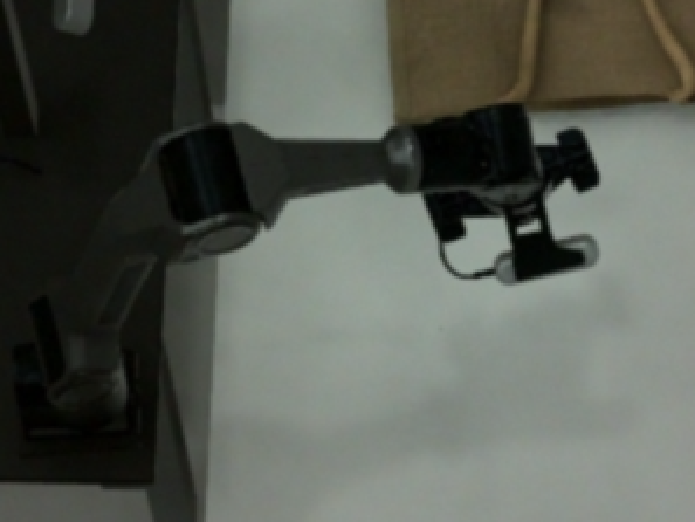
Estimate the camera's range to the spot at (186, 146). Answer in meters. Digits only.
3.91
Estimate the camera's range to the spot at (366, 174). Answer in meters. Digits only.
3.94
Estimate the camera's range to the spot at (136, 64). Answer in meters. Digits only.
4.40
